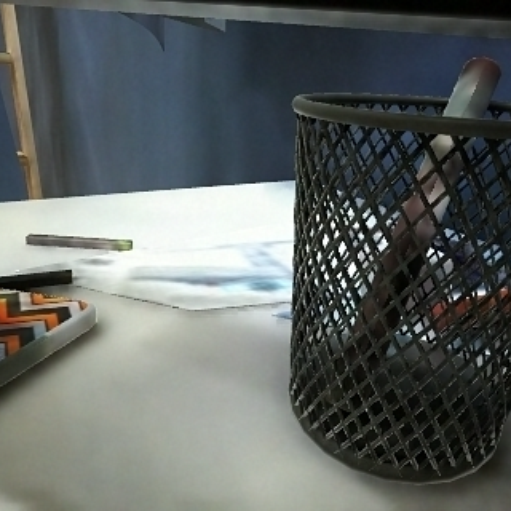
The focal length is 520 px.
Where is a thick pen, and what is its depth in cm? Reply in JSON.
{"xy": [478, 74], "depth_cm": 17.9}
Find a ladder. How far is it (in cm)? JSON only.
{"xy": [11, 31], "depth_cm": 130.3}
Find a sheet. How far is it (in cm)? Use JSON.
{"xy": [173, 278], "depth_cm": 27.1}
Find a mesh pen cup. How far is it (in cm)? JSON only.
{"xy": [420, 415], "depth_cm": 16.7}
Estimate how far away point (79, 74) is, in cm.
128.8
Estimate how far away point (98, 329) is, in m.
0.221
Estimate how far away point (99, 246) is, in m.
0.310
